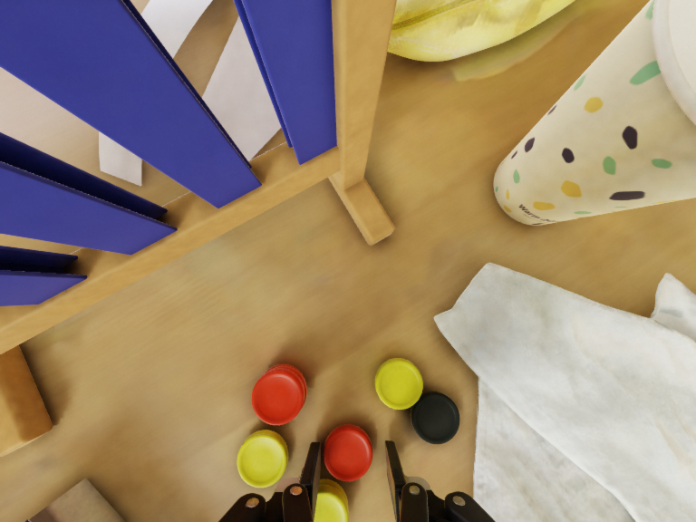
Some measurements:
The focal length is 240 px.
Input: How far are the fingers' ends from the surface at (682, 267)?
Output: About 0.28 m.
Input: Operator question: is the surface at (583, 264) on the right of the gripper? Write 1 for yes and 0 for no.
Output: 1
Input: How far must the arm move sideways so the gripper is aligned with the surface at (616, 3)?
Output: 0.23 m to the right.
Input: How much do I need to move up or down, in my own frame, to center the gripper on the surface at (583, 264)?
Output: 0.13 m up.
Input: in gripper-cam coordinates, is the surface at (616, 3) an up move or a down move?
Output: Up.
